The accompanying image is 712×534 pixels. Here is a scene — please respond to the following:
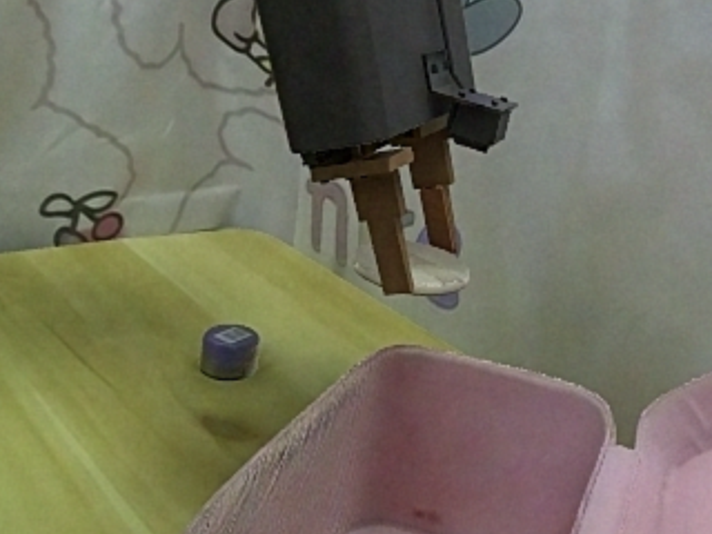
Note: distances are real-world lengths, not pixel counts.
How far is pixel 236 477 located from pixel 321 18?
0.171 metres

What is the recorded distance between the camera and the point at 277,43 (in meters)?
0.379

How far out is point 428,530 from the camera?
46.5 centimetres

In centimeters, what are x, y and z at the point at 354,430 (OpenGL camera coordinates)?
(0.1, -7.2, -44.2)

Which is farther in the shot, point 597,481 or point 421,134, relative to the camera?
point 421,134

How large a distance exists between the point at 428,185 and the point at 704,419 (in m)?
0.175

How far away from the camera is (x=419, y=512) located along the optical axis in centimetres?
46.6

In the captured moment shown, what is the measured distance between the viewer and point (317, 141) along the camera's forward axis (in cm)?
38.5

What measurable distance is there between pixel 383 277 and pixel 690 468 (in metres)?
0.159

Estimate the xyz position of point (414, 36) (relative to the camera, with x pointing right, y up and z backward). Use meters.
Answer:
(0.026, 0.103, -0.413)

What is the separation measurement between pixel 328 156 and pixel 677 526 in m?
0.204

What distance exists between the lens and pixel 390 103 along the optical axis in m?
0.384

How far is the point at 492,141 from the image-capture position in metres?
0.416

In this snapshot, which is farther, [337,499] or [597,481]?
[337,499]

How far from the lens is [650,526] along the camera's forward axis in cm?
35.7

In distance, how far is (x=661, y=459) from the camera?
1.329 ft
